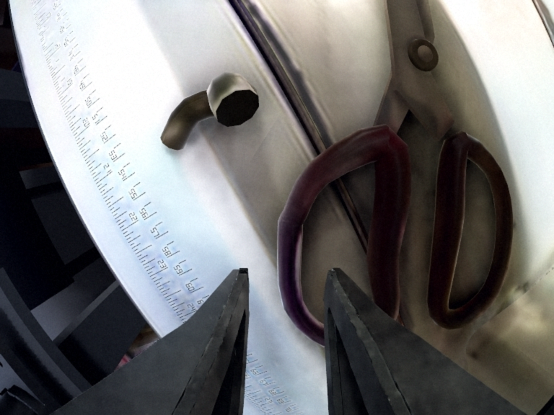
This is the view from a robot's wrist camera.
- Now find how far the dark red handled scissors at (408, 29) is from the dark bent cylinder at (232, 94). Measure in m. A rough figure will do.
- ~0.08 metres
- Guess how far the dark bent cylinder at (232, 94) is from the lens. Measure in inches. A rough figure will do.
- ~3 inches
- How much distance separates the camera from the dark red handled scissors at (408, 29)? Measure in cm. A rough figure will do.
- ~9 centimetres
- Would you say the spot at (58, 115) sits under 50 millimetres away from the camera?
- no
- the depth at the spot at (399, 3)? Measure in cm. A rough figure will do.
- ~9 centimetres
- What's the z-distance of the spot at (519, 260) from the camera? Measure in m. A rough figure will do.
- ~0.13 metres
